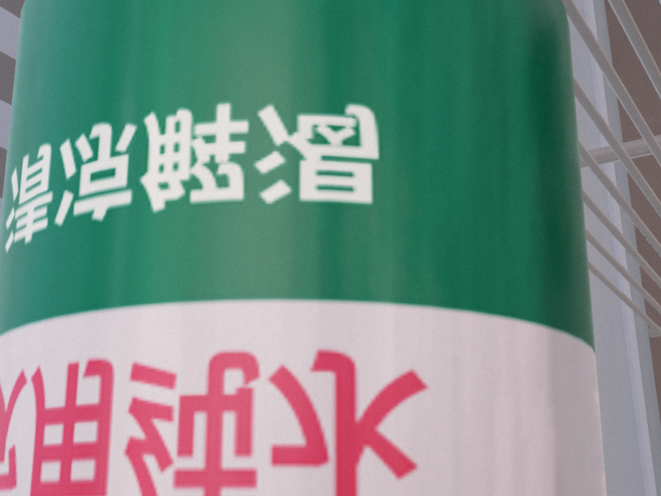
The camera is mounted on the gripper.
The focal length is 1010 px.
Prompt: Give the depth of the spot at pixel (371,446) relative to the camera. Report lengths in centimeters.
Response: It's about 7.5 centimetres away.

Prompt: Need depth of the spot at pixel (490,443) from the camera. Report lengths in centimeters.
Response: Approximately 7.9 centimetres.

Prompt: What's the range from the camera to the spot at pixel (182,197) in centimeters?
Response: Approximately 8.1 centimetres.

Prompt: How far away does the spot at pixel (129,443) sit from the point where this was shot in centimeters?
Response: Looks like 7.7 centimetres.

